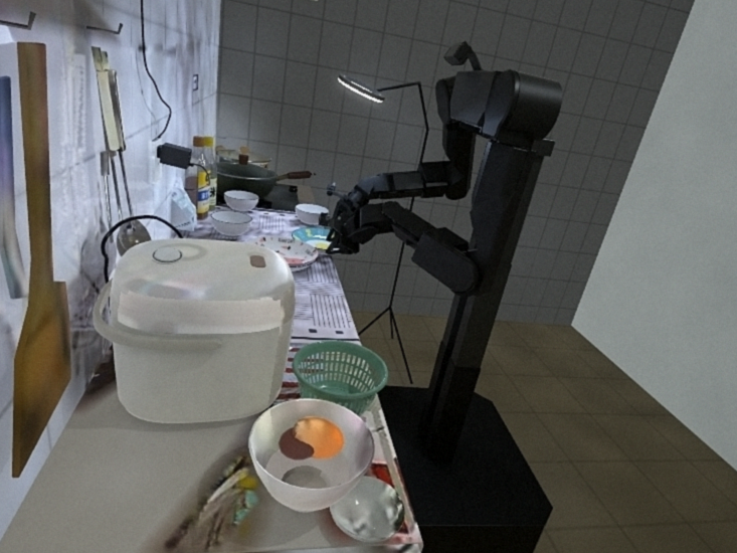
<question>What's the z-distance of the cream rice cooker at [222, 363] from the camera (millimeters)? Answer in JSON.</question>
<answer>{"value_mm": 619}</answer>
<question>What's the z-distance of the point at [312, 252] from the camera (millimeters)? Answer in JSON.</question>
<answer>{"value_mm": 1281}</answer>
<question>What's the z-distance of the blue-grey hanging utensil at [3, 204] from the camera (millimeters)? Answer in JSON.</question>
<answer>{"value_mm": 391}</answer>
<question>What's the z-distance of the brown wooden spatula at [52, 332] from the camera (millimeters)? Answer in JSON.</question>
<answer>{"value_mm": 455}</answer>
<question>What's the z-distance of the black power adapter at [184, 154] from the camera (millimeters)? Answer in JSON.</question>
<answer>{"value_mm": 1037}</answer>
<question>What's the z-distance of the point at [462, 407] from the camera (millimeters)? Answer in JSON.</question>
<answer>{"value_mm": 1393}</answer>
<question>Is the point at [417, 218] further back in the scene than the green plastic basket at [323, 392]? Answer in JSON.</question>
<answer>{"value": true}</answer>
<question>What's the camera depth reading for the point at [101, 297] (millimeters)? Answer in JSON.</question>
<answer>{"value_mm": 642}</answer>
